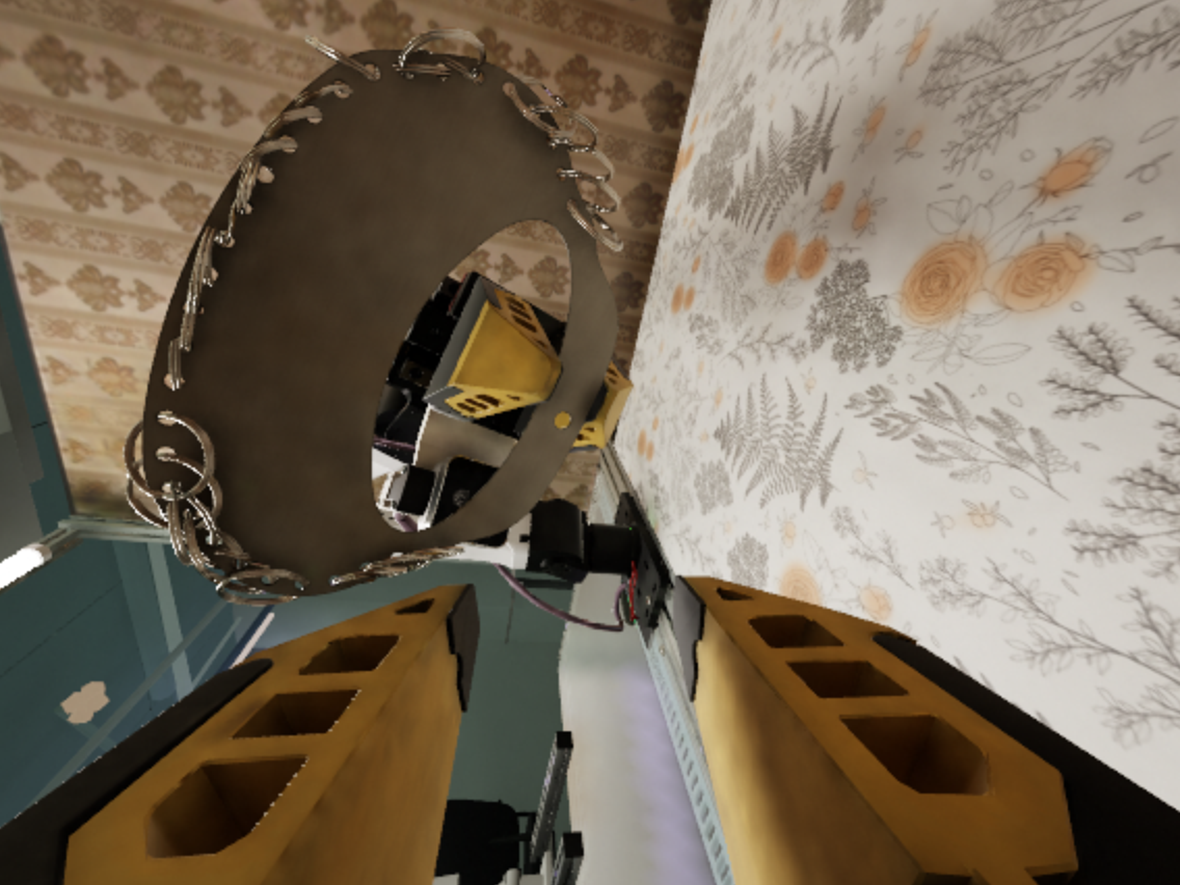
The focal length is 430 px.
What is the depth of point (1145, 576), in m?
0.131
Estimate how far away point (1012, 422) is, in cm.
17.0
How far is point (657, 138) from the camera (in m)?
0.682
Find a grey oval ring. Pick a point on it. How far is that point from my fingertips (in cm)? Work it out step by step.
Where the fingertips would meet: pixel (579, 601), depth: about 9.2 cm
Grey oval ring: pixel (291, 406), depth: about 12.2 cm
Forward = object depth - fingertip depth = 12.2 - 9.2 = 3.0 cm
Right of the fingertips: about -8.2 cm
Down from the fingertips: about -4.2 cm
Total distance = sqrt(forward^2 + right^2 + down^2) = sqrt(3.0^2 + (-8.2)^2 + (-4.2)^2) = 9.7 cm
